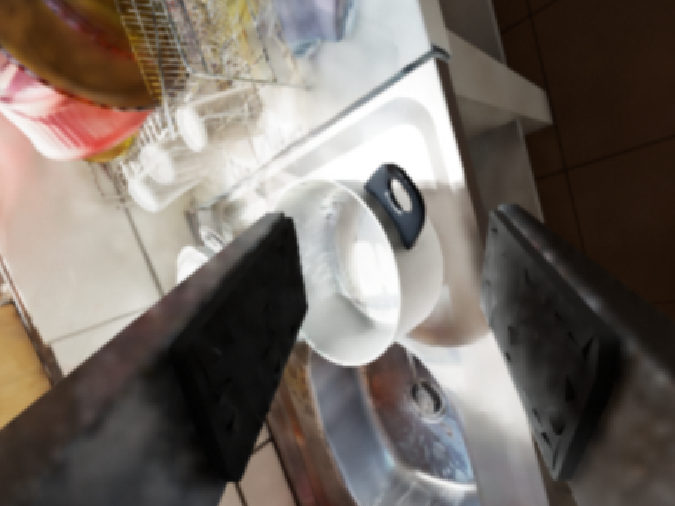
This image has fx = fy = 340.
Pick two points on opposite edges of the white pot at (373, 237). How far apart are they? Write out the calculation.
Physical span ≈ 20.6 cm
Opposite edges: (345, 180), (380, 355)
Span in pixels = √((380 − 345)² + (355 − 180)²) = 178 px
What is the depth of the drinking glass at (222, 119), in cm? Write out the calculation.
Physical span ≈ 10.4 cm
Opposite edges: (180, 131), (265, 107)
Span in pixels = √((265 − 180)² + (131 − 107)²) = 88 px
Distance = focal length × physical span ÷ span in pixels = 340 × 10.4 ÷ 88 = 40.2 cm
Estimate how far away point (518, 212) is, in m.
0.068
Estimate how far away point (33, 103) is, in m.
0.433
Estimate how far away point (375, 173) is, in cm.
33.4
